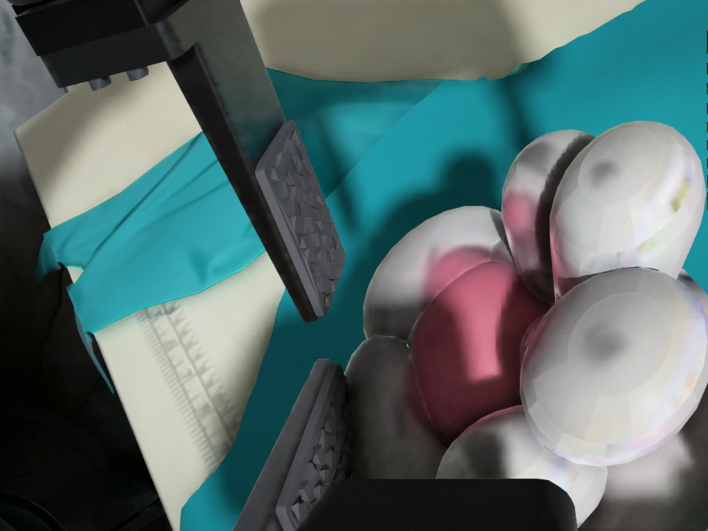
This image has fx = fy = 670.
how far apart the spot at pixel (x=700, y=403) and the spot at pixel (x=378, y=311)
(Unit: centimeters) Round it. 7
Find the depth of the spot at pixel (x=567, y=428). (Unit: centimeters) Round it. 10
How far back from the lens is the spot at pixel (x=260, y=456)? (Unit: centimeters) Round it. 31
